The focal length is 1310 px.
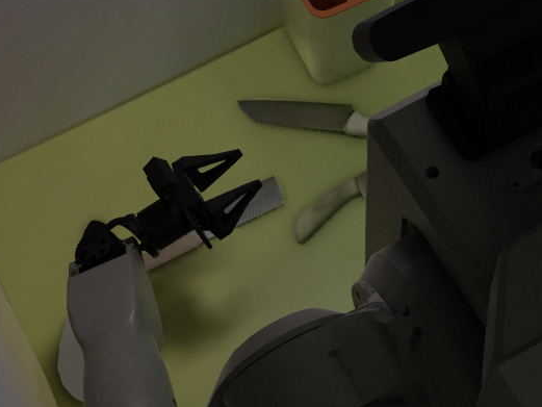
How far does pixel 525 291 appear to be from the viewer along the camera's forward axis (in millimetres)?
821

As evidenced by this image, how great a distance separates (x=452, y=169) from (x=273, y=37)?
3.776ft

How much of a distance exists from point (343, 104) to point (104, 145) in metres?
0.371

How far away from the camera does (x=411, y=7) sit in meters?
0.878

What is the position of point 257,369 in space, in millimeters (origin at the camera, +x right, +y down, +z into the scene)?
(-10, 121, 964)

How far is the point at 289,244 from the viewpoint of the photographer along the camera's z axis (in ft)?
6.300

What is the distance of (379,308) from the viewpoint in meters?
0.968

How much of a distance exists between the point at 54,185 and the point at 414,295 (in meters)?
1.115

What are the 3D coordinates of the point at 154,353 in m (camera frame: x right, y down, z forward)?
(-0.134, 0.172, 1.502)

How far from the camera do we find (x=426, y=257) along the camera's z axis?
3.201ft

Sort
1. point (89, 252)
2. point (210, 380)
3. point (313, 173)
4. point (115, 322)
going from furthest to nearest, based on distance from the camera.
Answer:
point (313, 173)
point (210, 380)
point (89, 252)
point (115, 322)

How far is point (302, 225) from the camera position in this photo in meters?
1.912

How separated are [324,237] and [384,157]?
95.9cm

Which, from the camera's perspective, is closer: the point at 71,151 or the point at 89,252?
the point at 89,252

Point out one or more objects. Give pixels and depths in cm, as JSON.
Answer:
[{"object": "white handled chef knife", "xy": [339, 115], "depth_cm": 198.9}]

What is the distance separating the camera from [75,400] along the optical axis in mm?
1843

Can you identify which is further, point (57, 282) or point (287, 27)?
point (287, 27)

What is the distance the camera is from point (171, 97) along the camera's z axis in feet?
6.660
